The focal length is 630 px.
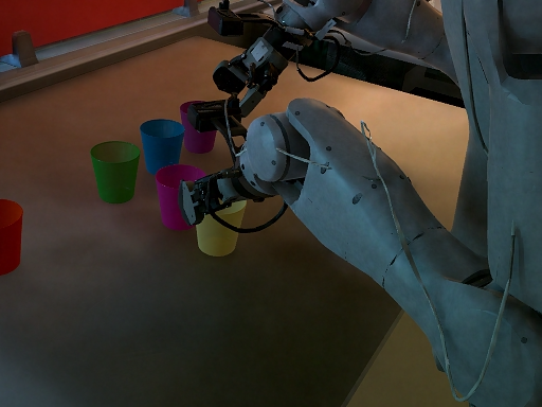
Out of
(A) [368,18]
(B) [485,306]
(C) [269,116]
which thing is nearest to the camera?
(B) [485,306]

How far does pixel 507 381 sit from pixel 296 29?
2.102 feet

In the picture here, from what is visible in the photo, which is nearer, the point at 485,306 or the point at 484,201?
the point at 485,306

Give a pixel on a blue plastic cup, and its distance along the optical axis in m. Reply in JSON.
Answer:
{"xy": [163, 139], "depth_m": 1.082}

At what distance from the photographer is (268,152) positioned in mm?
664

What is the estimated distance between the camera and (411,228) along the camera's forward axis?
573mm

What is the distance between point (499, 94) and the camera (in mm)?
453

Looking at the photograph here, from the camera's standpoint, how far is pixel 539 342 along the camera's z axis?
0.46m

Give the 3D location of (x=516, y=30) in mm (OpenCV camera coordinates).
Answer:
(167, -118, 430)

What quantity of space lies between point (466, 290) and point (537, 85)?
0.17 meters

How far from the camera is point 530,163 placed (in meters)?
0.44

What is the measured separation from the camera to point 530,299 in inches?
18.29

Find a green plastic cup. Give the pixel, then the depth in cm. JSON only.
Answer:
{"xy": [124, 170], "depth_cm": 100.2}

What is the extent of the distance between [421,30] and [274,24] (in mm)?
241

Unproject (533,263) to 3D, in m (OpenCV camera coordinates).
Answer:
(0.189, 0.043, 0.456)

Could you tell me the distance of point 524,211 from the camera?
1.478 ft

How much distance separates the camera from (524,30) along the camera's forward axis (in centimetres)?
42.7

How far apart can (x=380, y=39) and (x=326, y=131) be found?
42.4 centimetres

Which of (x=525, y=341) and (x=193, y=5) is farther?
(x=193, y=5)
